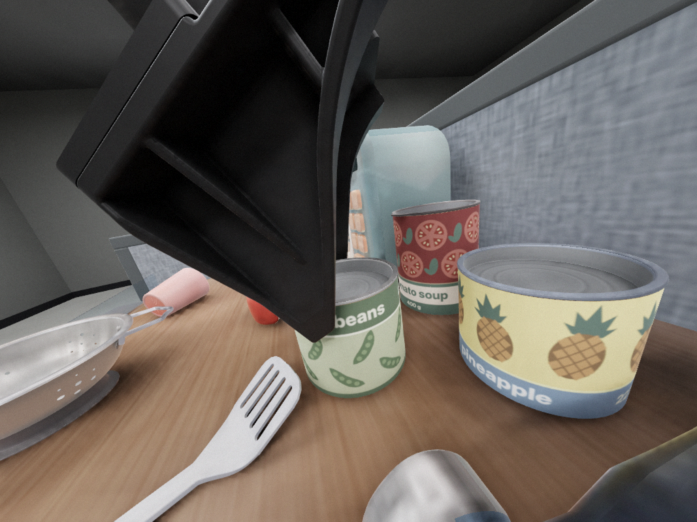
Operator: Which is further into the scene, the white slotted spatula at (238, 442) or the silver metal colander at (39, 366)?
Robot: the silver metal colander
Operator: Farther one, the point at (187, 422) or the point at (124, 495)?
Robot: the point at (187, 422)
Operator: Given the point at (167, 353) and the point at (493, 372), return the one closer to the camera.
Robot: the point at (493, 372)
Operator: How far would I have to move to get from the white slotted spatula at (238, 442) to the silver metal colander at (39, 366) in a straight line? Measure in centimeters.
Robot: 17.8 centimetres
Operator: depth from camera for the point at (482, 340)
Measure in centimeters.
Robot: 9.2 centimetres
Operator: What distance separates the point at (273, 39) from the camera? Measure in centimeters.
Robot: 4.8 centimetres
